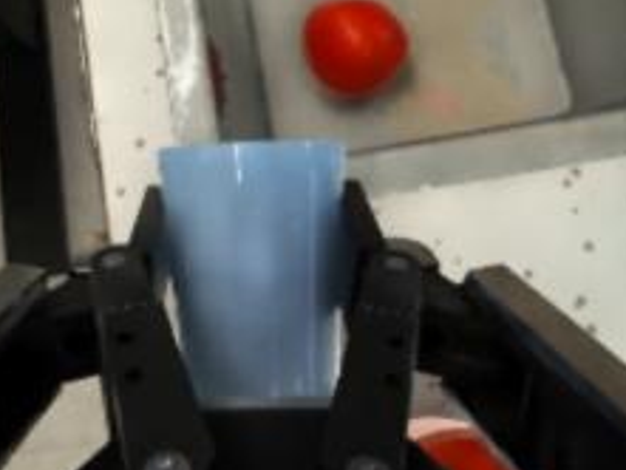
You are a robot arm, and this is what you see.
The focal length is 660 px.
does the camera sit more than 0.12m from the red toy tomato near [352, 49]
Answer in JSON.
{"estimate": true}

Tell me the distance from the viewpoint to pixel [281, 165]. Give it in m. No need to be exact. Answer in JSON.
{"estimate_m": 0.15}

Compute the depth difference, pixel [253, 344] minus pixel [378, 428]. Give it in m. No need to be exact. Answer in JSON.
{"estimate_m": 0.06}

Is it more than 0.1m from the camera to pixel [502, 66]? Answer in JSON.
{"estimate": true}

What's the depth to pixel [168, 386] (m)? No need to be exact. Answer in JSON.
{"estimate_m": 0.10}

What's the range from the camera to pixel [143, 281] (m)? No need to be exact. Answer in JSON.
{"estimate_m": 0.13}

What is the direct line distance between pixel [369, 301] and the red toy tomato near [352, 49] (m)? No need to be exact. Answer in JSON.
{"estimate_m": 0.15}

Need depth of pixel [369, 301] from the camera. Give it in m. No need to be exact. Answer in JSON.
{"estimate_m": 0.13}

